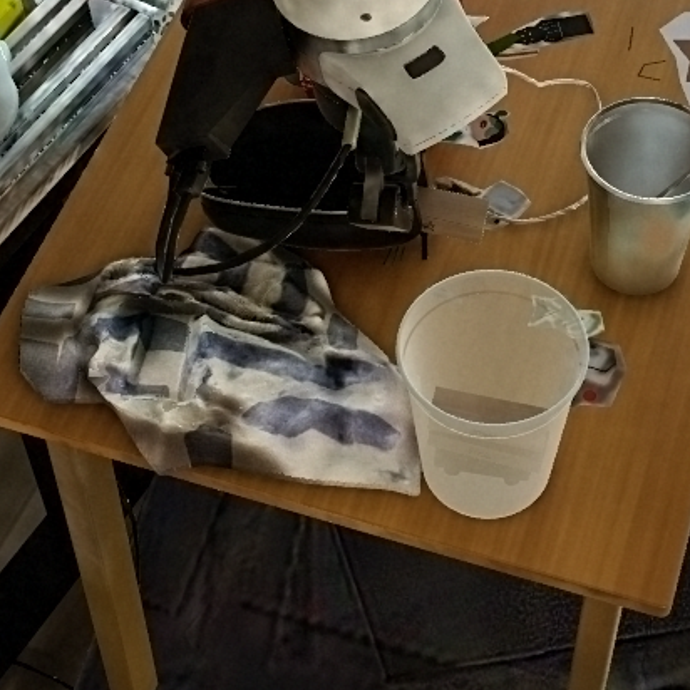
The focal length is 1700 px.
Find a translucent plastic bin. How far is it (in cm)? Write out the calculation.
Position in the image: (525, 345)
Opposite edges: (439, 500), (520, 272)
Size in the image = sqrt((520 - 439)^2 + (500 - 272)^2) = 242 px
Actual size: about 16.1 cm
Distance = focal length * actual size / size in the image = 1700 * 16.1 / 242 = 113.1 cm
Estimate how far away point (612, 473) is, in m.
1.125
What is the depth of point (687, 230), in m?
1.164
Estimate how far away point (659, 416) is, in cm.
115.2
